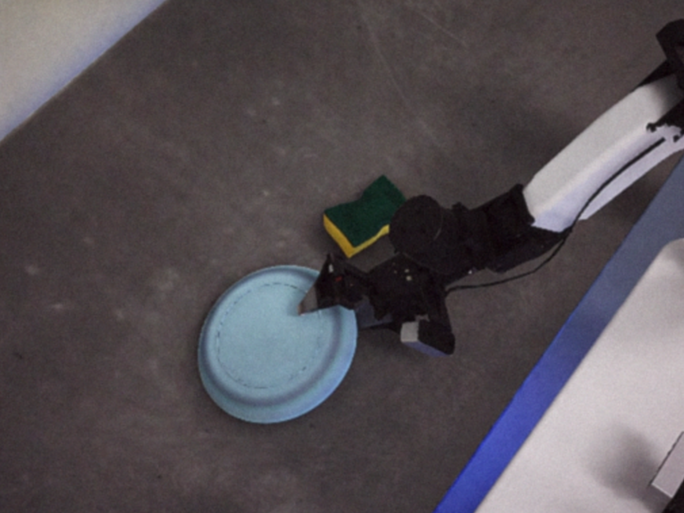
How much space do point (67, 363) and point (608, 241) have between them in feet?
2.255

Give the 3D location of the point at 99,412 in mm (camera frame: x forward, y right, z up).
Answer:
(1017, -282, -181)

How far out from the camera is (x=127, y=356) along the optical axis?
1.052 m

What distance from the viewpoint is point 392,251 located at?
1.115 meters

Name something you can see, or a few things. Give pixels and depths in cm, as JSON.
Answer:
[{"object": "blue plate", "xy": [295, 366], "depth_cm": 97.8}]

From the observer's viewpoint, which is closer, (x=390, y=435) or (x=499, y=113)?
(x=390, y=435)

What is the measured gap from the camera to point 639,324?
3.445ft

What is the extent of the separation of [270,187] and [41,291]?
1.054 feet

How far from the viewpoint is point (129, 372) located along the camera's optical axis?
1.041 metres

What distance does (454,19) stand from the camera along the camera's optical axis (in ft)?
4.321

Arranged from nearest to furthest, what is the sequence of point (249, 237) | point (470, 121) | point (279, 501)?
point (279, 501) < point (249, 237) < point (470, 121)

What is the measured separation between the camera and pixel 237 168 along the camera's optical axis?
1189mm

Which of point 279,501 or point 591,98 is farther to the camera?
point 591,98

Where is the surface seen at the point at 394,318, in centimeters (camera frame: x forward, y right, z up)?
(98.7, 6.0, -7.0)

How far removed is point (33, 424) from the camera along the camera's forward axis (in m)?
1.012

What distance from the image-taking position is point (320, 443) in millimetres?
990

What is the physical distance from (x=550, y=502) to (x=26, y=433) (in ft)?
1.950

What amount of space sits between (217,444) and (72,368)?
8.05 inches
